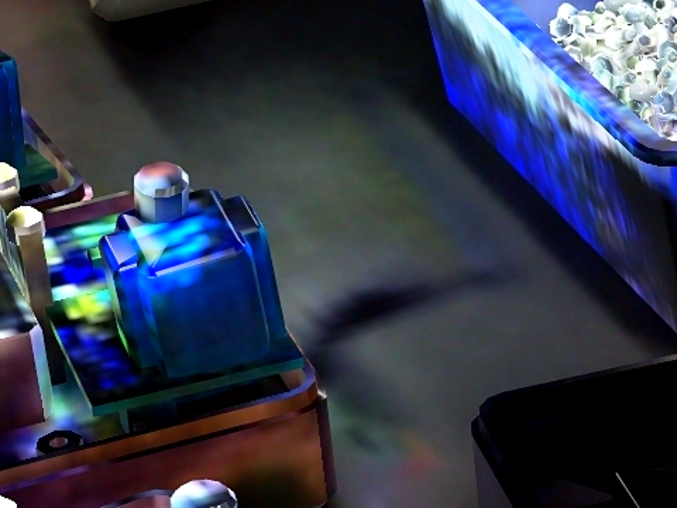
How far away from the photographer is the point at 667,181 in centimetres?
42.5

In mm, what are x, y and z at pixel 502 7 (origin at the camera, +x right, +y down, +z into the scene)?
(26, -38, 469)

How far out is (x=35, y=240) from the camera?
1.376 feet

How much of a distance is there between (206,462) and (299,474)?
14 mm

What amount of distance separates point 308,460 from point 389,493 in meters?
0.016

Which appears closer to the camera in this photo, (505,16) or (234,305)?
(234,305)

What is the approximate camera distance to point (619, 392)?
403 mm

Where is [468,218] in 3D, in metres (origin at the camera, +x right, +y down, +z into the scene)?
(0.021, -0.006, 0.488)

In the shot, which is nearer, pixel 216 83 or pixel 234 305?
pixel 234 305

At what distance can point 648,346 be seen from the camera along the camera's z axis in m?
0.447

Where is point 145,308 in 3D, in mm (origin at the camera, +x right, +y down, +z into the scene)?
(-26, 7, 402)

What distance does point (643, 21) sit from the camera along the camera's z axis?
20.22 inches

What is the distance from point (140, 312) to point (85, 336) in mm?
16

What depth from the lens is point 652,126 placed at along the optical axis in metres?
0.477

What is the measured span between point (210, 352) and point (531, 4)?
138 millimetres

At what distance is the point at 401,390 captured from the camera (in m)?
0.443

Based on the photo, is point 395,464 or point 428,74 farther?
point 428,74

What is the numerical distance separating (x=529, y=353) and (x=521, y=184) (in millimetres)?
55

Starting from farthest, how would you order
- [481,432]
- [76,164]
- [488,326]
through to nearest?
[76,164] → [488,326] → [481,432]

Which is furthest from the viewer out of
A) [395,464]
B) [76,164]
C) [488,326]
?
[76,164]

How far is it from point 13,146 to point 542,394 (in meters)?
0.113

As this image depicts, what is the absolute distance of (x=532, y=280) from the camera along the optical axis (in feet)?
1.535

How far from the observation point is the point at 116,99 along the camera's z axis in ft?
1.779
